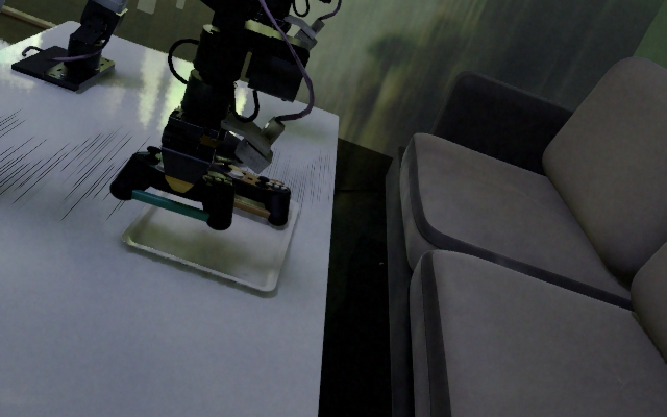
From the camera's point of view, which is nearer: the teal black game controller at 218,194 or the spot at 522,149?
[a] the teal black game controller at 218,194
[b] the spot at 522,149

[a]

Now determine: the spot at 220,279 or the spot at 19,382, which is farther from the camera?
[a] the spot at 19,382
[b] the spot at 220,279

[b]

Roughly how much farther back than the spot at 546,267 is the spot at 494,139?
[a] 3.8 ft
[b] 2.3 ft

[b]

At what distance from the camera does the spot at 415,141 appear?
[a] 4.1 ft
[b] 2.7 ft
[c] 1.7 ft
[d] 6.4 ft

[d]

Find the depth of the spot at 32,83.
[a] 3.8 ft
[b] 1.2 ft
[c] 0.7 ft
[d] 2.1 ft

[a]

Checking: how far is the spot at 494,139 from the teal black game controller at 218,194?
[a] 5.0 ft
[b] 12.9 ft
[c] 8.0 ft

[a]

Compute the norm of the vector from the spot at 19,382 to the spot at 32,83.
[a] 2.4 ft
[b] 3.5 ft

[a]

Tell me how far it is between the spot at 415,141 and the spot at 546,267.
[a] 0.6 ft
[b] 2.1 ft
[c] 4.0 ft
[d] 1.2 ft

[b]

